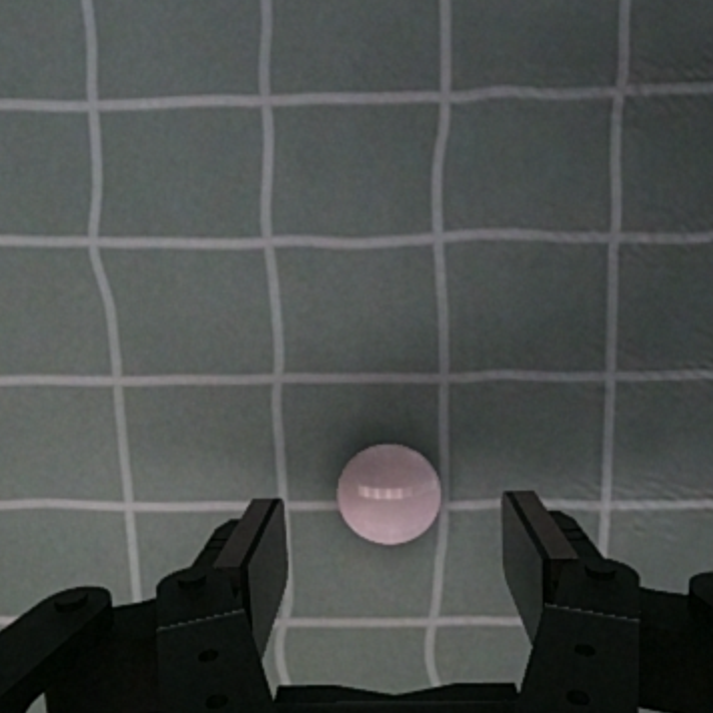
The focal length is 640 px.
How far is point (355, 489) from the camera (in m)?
0.18
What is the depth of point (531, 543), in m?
0.12
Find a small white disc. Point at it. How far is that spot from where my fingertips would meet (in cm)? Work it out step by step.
Where the fingertips would meet: at (392, 539), depth ~ 14.9 cm
Small white disc: at (371, 485), depth ~ 17.6 cm
Ahead = object depth - fingertip depth = 17.6 - 14.9 = 2.7 cm
Right of the fingertips ~ -0.4 cm
Down from the fingertips ~ -0.7 cm
Distance = sqrt(ahead**2 + right**2 + down**2) = sqrt(2.7**2 + (-0.4)**2 + (-0.7)**2) = 2.8 cm
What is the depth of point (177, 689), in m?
0.07
